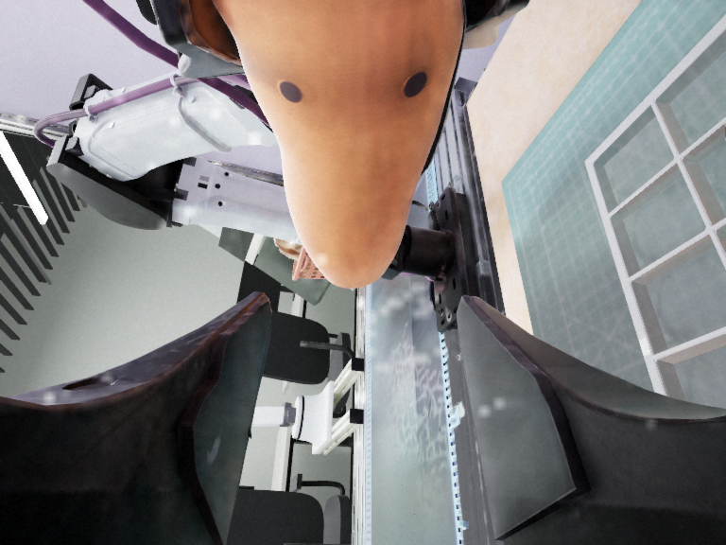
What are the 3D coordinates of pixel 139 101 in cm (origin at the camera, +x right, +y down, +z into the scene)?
(-16.9, -12.9, 32.7)

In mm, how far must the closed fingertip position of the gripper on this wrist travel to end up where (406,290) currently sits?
649

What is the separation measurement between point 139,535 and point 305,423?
1092mm

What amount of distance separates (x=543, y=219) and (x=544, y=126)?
105 mm

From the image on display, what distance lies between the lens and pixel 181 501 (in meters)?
0.091

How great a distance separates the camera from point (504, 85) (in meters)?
0.548

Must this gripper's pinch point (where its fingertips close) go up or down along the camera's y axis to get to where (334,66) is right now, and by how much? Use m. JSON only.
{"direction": "up", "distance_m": 0.041}

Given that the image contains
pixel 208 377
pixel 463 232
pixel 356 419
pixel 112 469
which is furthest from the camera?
pixel 356 419

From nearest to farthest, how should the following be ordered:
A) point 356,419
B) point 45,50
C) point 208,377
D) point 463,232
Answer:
point 208,377, point 463,232, point 45,50, point 356,419

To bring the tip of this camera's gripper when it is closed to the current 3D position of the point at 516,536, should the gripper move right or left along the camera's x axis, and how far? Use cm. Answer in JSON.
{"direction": "right", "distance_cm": 3.6}

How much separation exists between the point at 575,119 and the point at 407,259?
0.776 ft

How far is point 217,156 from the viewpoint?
2.816 ft

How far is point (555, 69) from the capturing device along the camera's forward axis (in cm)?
44.5

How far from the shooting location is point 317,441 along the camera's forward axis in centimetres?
112.0

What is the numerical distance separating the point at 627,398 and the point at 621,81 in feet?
1.203

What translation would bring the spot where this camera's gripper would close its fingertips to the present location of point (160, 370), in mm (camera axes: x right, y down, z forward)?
(-40, 14, -59)

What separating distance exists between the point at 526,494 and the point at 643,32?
0.383 m

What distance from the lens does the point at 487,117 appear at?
581 millimetres

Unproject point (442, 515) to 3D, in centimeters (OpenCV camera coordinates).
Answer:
(9.7, 29.5, 52.6)

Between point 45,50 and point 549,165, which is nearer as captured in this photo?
point 549,165

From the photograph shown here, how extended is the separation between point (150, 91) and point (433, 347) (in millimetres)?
474

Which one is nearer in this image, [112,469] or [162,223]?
[112,469]

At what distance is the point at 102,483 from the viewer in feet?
0.213

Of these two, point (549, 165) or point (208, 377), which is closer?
point (208, 377)

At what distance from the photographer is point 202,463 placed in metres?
0.094

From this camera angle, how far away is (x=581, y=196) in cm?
37.3

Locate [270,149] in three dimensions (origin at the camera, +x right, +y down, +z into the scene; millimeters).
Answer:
(-179, -239, 839)
